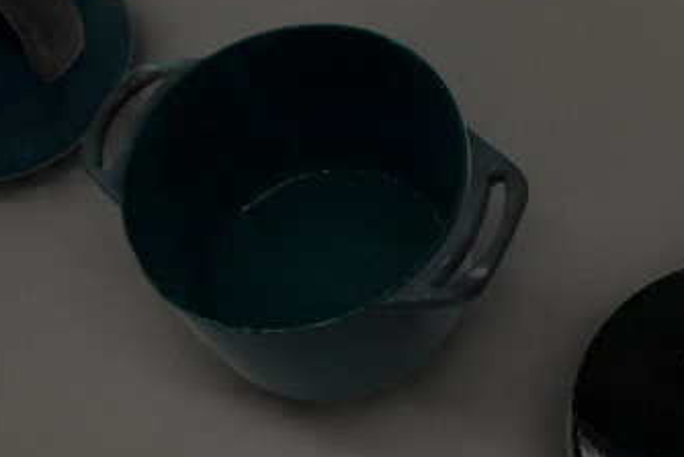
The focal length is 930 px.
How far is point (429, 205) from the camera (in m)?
0.365
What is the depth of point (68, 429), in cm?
37.1
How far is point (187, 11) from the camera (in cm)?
43.7
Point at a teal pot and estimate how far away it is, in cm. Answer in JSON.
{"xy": [281, 199], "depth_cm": 38.3}
